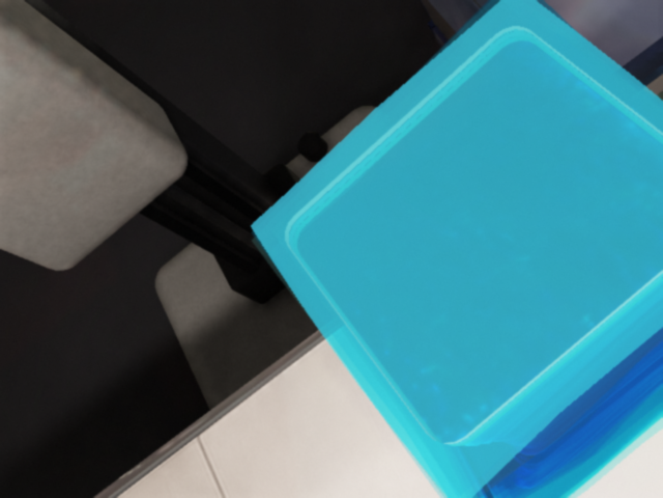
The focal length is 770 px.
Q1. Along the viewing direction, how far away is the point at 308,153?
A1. approximately 45.7 inches

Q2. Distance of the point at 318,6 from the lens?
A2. approximately 61.1 inches

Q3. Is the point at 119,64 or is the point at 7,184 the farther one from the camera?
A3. the point at 119,64

